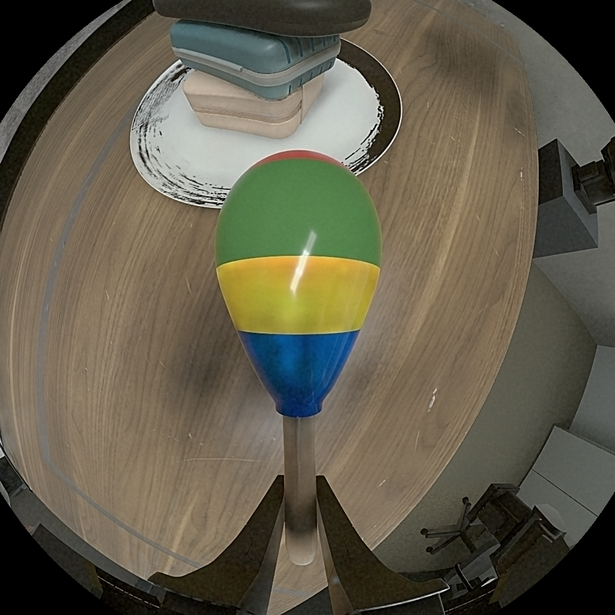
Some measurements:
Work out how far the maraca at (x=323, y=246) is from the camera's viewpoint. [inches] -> 2.2 in
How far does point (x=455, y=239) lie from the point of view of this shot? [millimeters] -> 180 mm
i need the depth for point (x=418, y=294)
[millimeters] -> 180 mm
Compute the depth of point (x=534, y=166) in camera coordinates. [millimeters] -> 183 mm
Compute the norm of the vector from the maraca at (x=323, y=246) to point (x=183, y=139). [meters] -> 0.210 m
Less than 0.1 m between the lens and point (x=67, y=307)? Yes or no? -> no
